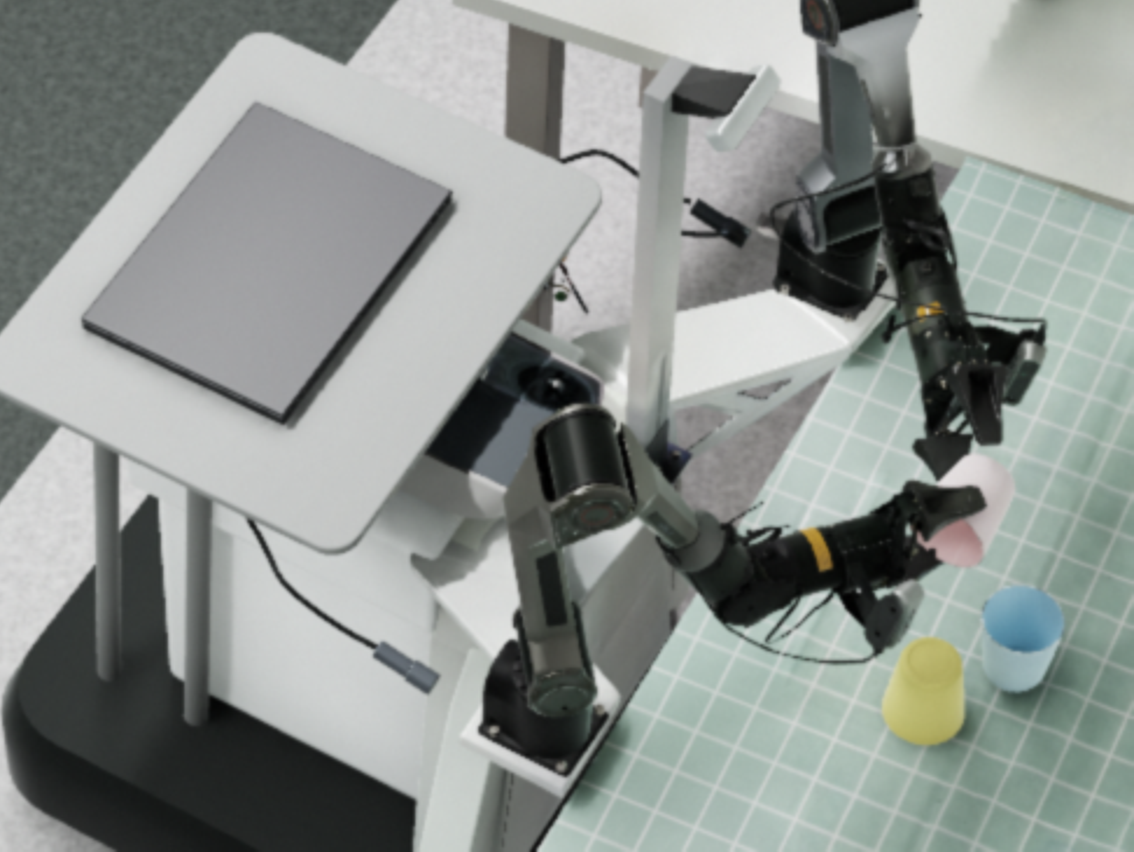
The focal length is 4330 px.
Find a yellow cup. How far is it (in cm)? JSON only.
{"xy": [929, 689], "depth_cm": 390.7}
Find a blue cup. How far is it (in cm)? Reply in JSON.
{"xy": [1006, 636], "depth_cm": 402.1}
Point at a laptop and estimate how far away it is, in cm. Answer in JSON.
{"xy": [316, 232], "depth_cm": 422.3}
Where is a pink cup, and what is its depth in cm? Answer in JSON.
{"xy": [997, 489], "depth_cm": 386.4}
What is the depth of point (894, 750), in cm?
395.7
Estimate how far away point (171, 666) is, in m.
4.624
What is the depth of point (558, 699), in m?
3.812
